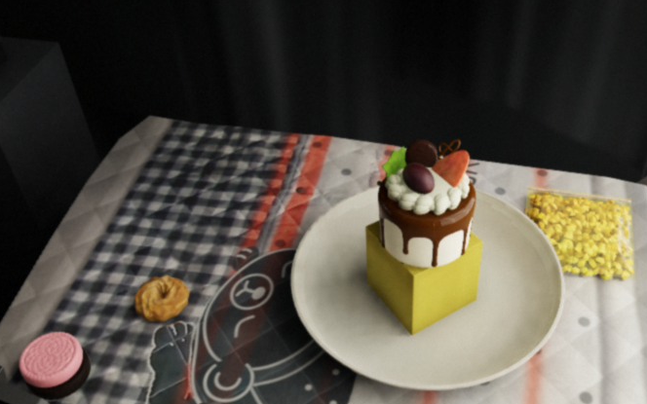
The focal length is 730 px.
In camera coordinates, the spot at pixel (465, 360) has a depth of 0.493 metres.
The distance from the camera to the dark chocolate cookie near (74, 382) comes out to 0.501 metres.
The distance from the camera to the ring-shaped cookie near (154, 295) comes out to 0.553 metres.
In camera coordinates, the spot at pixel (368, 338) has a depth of 0.514 metres.
